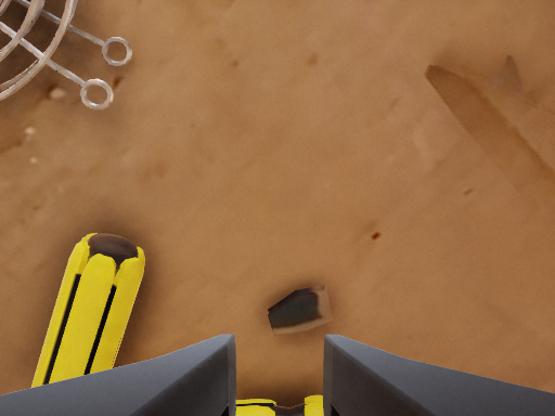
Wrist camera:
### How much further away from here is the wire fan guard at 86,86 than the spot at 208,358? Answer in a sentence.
The front-to-back separation from the spot at 208,358 back to the wire fan guard at 86,86 is 79 millimetres.

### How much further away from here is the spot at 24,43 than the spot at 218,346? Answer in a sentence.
The front-to-back separation from the spot at 218,346 back to the spot at 24,43 is 63 millimetres.

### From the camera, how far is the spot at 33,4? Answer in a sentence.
The spot at 33,4 lies at roughly 144 millimetres from the camera.

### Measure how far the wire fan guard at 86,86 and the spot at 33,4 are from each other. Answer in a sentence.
Measured point to point, the wire fan guard at 86,86 and the spot at 33,4 are 23 millimetres apart.

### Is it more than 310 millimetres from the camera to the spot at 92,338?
Nope.

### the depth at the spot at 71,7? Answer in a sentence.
From the viewpoint of this photo, the spot at 71,7 is 144 millimetres away.

